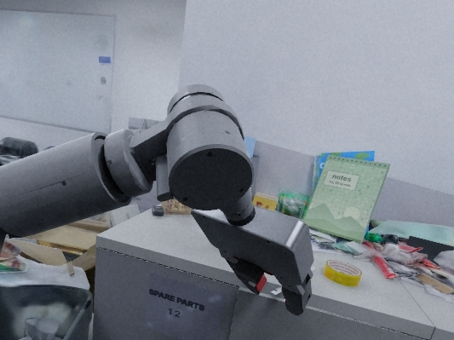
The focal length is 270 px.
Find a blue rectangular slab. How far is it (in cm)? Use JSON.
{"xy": [317, 170], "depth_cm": 109.1}
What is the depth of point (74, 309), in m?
0.852
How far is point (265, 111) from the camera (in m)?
1.175
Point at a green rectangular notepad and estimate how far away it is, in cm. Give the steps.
Location: (336, 196)
Endpoints: (331, 235), (359, 159)
Size in the image = sqrt((359 - 331)^2 + (235 - 159)^2) = 81 px
Physical size: about 29.8 cm
Depth = focal length * physical size / size in the image = 270 * 29.8 / 81 = 99.3 cm
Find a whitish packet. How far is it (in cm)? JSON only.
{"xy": [393, 251], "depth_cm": 83.0}
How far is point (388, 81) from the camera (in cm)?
103.4
